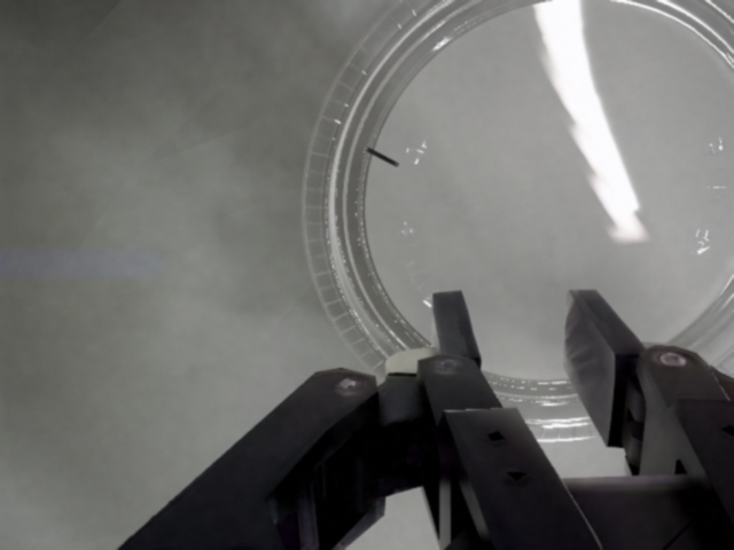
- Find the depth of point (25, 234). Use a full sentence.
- The distance from the camera to point (25, 234) comes out to 6.9 in.
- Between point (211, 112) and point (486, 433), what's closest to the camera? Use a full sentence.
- Of the two, point (211, 112) and point (486, 433), the one nearest the camera is point (486, 433).
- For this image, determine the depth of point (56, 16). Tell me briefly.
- Point (56, 16) appears at a camera distance of 6.1 in.
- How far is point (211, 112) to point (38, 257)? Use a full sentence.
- A string stretched from point (211, 112) to point (38, 257) would measure 2.4 in.
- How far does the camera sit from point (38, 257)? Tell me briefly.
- Point (38, 257) is at a depth of 6.9 in.
